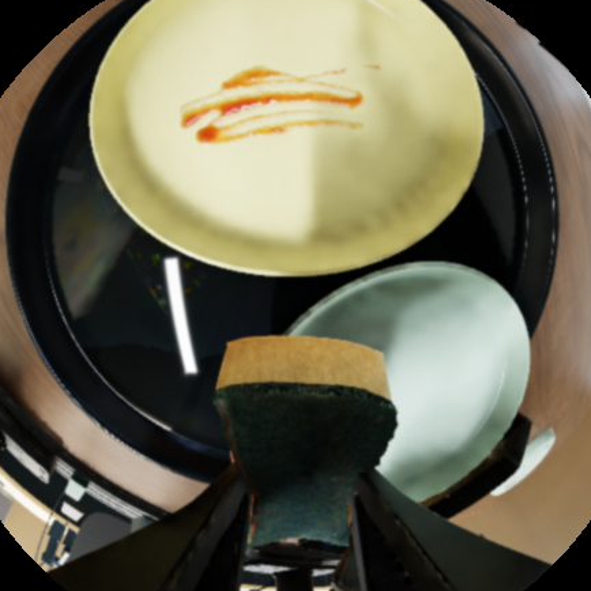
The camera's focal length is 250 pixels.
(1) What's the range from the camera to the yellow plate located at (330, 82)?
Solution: It's roughly 3.4 inches from the lens.
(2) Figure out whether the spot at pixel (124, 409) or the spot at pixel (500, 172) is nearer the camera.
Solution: The spot at pixel (500, 172) is in front.
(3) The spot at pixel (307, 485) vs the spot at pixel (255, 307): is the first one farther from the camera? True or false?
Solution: false
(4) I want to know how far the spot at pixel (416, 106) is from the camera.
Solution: 3.6 inches from the camera.
